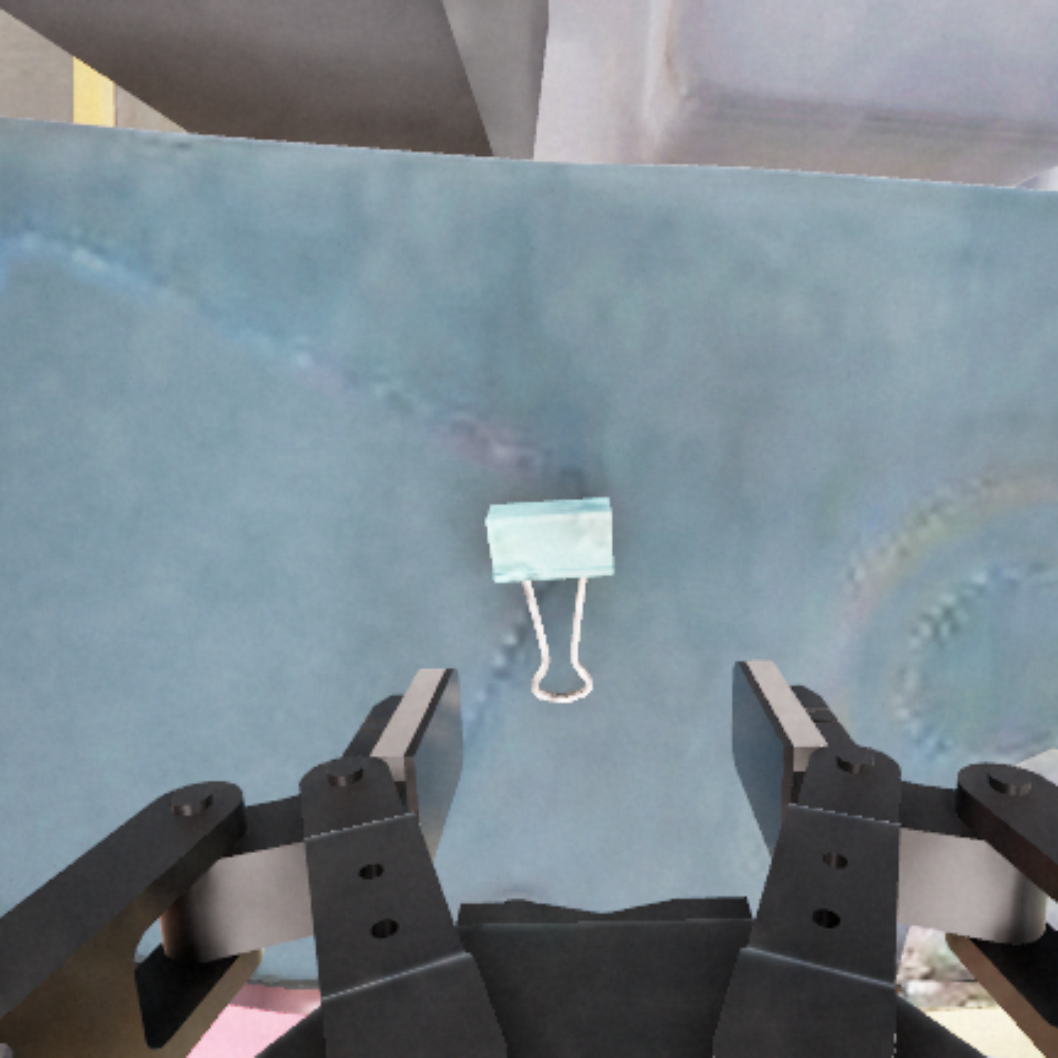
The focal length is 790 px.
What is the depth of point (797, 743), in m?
0.12
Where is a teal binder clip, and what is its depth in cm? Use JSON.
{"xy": [562, 532], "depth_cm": 19.6}
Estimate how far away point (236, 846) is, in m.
0.10
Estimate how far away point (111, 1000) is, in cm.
8.1
